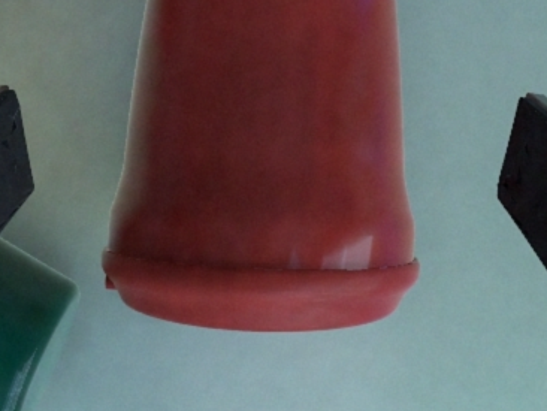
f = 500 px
What's the range from the camera to the red tumbler near (x=286, y=93)?
[A] 0.104 m
[B] 0.052 m
Answer: A
is pixel (x=317, y=156) closer than 0.2 m to the camera
[A] No
[B] Yes
Answer: B
Distance from camera to pixel (x=387, y=90): does it exceed 0.2 m?
[A] No
[B] Yes
Answer: A
i need the depth for pixel (x=6, y=115)
[A] 0.053 m
[B] 0.033 m
[C] 0.085 m
Answer: C
What is the distance between the camera and pixel (x=120, y=232)?
[A] 0.246 m
[B] 0.114 m
Answer: B
Camera-to-pixel (x=305, y=36) range?
[A] 0.052 m
[B] 0.212 m
[C] 0.026 m
[D] 0.105 m
Answer: D
